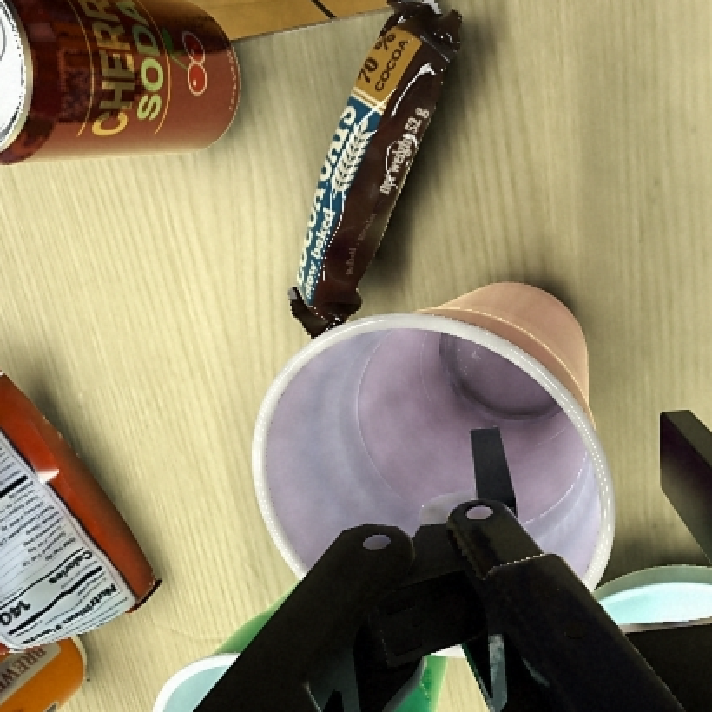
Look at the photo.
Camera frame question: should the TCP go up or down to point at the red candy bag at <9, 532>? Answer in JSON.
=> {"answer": "down"}
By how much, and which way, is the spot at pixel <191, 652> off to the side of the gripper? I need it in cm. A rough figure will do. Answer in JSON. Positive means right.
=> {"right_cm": -17}
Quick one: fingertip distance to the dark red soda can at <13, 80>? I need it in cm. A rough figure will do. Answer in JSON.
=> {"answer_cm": 18}
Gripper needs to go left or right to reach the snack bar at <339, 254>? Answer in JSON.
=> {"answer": "left"}
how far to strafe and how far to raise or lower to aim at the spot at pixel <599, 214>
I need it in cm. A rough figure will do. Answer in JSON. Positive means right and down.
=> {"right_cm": 3, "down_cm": -5}
